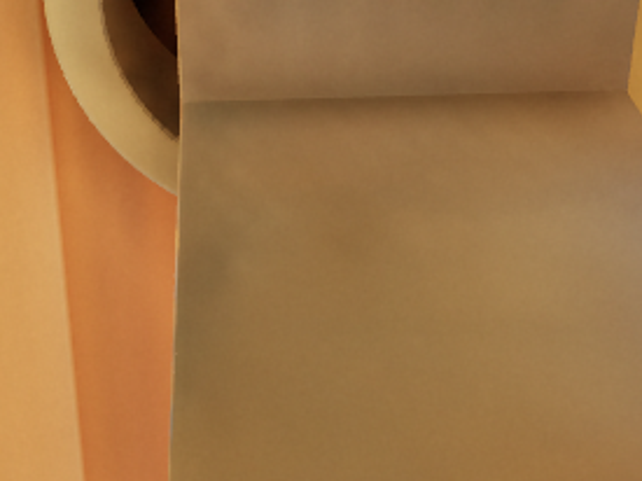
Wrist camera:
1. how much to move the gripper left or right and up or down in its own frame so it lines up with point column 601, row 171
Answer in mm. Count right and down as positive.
(6, -11)
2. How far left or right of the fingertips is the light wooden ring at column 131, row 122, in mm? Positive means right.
-22
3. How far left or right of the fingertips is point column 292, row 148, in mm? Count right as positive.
-11
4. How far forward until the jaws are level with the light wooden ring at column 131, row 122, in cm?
3.1
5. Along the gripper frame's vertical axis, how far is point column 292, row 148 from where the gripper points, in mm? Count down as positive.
-10
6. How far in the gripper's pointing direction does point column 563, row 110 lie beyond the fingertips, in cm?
1.4
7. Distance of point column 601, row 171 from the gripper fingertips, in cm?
1.4
